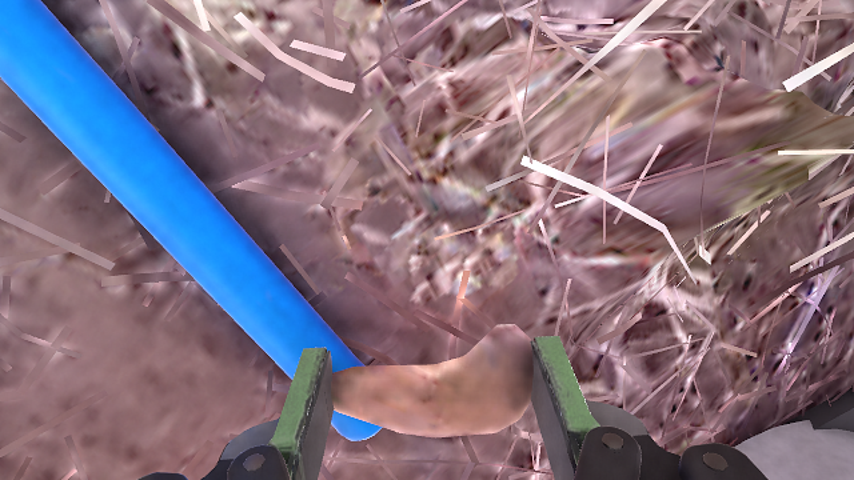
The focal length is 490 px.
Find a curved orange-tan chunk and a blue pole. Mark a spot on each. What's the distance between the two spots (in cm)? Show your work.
Curved orange-tan chunk: at (427, 399), depth ≈ 14.7 cm
Blue pole: at (54, 70), depth ≈ 16.2 cm
Gap across the image ≈ 16.0 cm
Depth gap = 16.2 - 14.7 = 1.5 cm
Total distance = √(gap across the image² + depth gap²) = √(16.0² + 1.5²) = 16.1 cm
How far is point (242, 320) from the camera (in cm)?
19.9
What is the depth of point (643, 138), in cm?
19.0
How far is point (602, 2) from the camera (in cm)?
19.5
